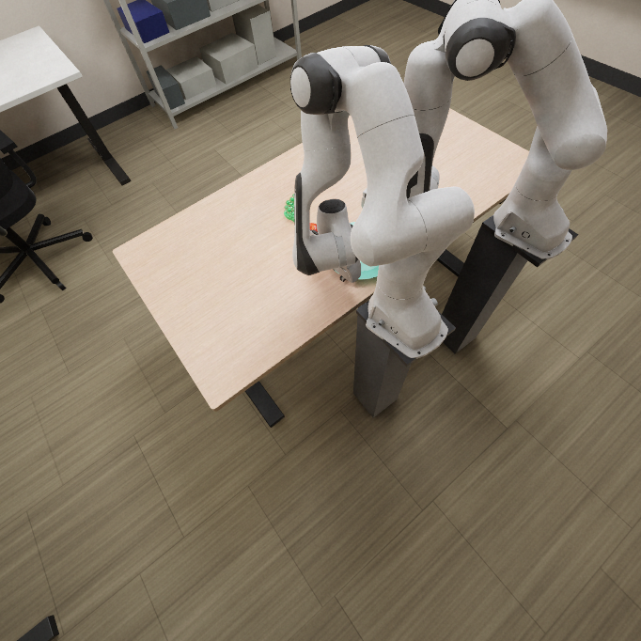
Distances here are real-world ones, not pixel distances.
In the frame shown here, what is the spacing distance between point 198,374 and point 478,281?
100.9cm

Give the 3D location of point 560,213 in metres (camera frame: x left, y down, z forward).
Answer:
(-0.664, -0.298, 1.071)

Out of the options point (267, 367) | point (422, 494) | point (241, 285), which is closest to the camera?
point (267, 367)

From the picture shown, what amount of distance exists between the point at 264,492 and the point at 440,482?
0.713 m

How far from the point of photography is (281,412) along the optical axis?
1.706 m

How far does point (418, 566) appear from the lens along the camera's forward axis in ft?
4.743

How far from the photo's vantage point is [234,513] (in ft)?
5.098

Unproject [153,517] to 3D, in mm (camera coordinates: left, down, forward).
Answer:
(685, 802, 1561)

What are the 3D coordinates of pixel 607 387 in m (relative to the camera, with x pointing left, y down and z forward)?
(-1.246, 0.289, 1.719)

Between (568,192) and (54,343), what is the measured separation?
3023mm

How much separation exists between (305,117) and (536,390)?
1.537 m

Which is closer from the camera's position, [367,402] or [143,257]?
[143,257]

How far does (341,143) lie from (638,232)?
210.0 cm

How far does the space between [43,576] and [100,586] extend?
0.240m

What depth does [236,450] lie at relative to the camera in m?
1.669

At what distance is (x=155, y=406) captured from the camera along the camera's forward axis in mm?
1781

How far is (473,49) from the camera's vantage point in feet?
2.276

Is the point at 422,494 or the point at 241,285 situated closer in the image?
the point at 241,285

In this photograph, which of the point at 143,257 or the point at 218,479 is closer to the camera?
the point at 143,257

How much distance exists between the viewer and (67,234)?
7.230 feet

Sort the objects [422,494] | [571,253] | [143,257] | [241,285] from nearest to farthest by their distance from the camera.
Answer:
[241,285] < [143,257] < [422,494] < [571,253]

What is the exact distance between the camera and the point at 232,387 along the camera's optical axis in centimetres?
109.3

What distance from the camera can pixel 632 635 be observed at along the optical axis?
133.3 cm
